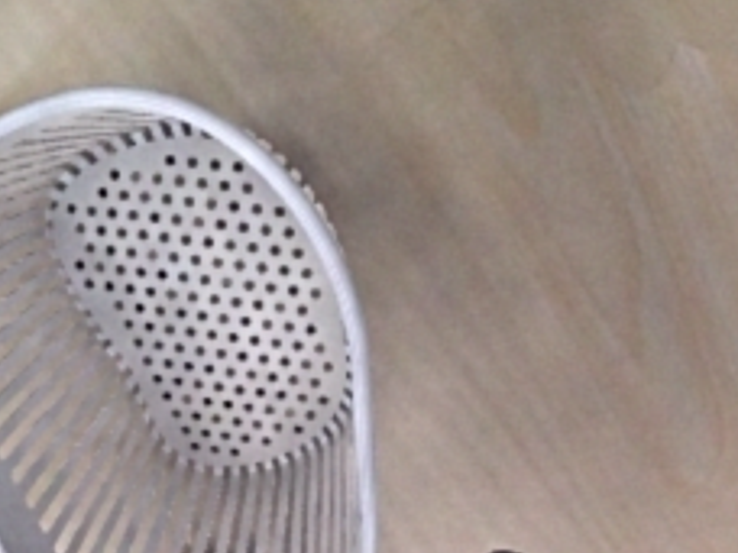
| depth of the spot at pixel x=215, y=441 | 22.4 cm |
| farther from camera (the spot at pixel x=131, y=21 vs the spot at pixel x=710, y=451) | the spot at pixel x=710, y=451 |
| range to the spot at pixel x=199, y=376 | 21.8 cm |
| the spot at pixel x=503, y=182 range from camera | 20.8 cm |
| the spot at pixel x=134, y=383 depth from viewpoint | 21.8 cm |
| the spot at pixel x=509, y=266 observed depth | 21.5 cm |
